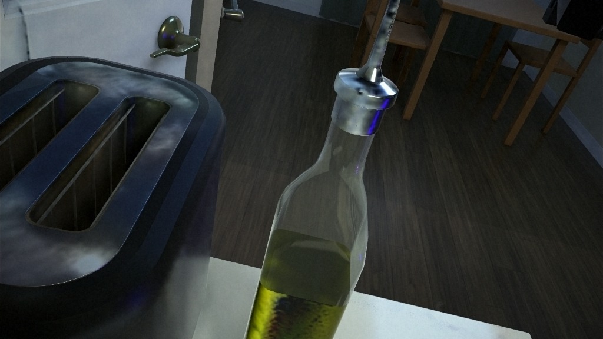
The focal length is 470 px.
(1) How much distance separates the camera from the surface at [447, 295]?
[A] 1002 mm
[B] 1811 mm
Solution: B
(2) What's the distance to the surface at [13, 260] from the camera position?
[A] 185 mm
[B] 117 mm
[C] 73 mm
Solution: A
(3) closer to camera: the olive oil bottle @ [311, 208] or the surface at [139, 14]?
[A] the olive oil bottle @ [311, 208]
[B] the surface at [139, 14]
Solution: A
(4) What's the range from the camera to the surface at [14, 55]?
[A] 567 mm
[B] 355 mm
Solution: A
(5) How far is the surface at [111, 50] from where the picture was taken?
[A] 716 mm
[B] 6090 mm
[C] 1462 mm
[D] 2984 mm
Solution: A
